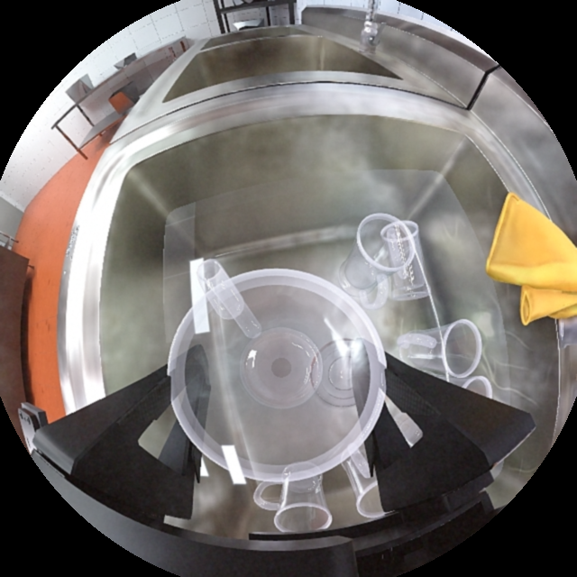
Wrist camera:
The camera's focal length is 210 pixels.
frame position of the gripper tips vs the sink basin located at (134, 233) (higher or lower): lower
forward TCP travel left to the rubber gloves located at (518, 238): 4.5 cm
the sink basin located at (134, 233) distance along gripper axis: 11.3 cm
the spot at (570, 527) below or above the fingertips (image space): below
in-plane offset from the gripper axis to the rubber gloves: 23.7 cm to the right and 6.2 cm up
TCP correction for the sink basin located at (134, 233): 14.3 cm to the left and 4.3 cm up
